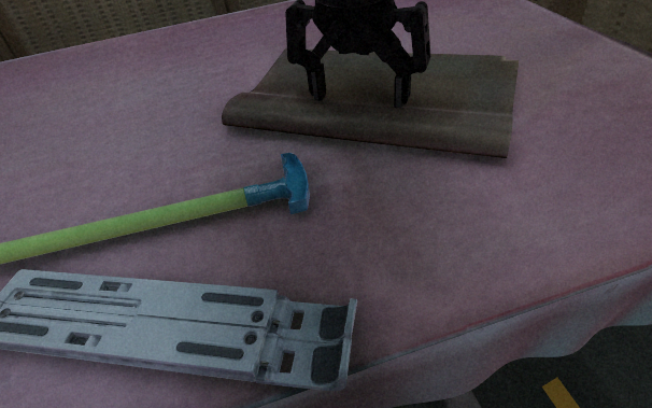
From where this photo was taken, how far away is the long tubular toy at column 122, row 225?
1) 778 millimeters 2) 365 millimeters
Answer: 2) 365 millimeters
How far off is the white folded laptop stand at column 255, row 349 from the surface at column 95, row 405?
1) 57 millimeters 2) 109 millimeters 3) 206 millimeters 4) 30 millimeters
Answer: 2) 109 millimeters
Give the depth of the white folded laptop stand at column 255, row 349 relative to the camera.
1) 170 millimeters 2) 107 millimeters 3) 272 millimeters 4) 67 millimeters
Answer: 3) 272 millimeters
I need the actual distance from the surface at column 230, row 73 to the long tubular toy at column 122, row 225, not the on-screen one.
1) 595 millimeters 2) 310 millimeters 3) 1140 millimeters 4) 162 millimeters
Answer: 2) 310 millimeters
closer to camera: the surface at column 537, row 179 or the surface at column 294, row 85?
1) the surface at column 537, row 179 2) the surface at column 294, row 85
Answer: 1) the surface at column 537, row 179
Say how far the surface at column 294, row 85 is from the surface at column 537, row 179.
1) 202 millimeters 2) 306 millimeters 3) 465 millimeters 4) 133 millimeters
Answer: 2) 306 millimeters
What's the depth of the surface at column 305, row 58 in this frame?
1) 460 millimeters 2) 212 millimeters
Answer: 1) 460 millimeters
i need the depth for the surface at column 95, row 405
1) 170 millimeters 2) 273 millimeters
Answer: 2) 273 millimeters
